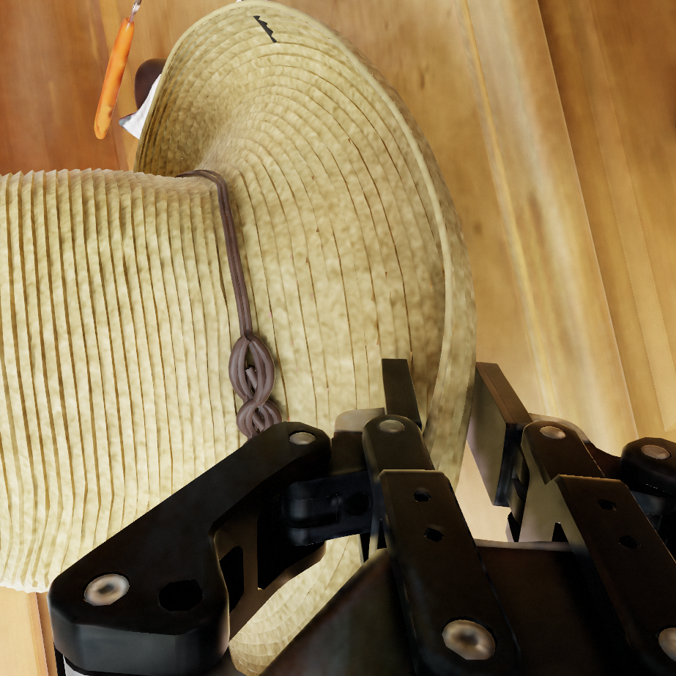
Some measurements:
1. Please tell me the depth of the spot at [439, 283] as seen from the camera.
18.1 centimeters.
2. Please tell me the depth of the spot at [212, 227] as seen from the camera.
19.6 centimeters.
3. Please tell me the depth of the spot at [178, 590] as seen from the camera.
8.4 centimeters.
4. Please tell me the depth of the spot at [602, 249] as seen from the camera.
21.4 centimeters.
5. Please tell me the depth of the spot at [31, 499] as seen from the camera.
18.0 centimeters.
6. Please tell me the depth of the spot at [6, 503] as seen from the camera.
18.1 centimeters.
